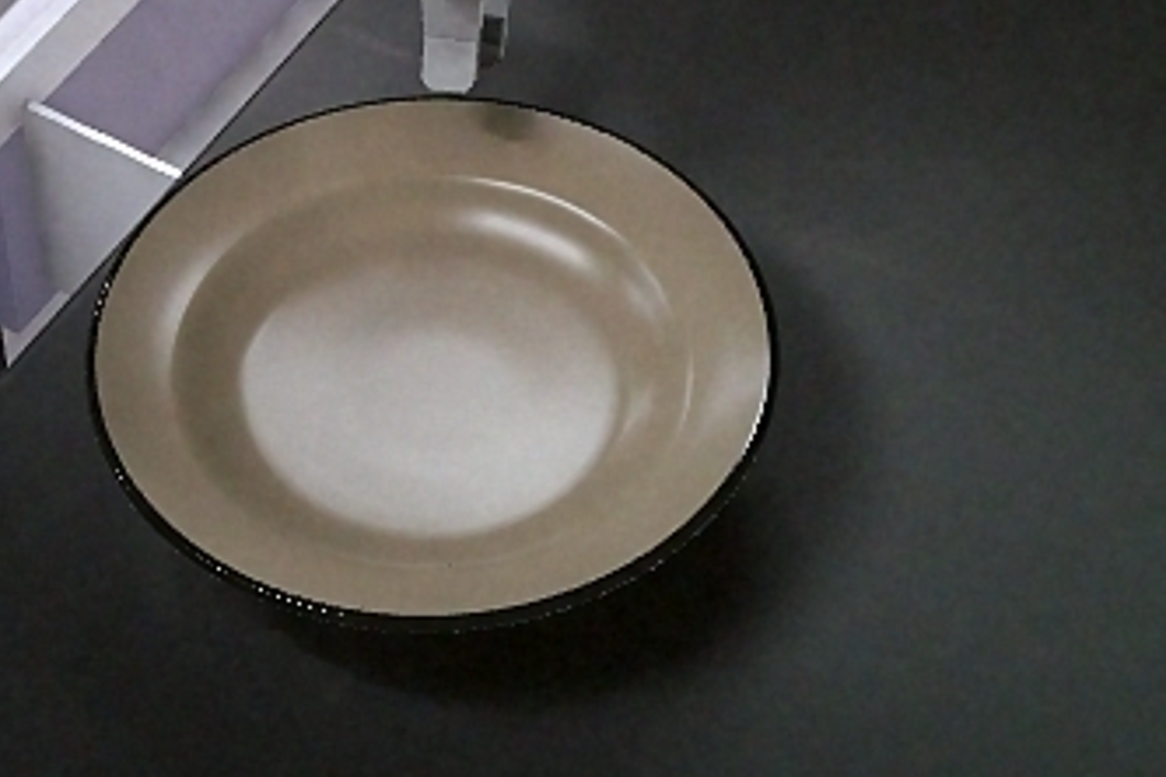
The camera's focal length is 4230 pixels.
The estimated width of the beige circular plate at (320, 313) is 23 centimetres.
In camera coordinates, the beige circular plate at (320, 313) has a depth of 144 centimetres.
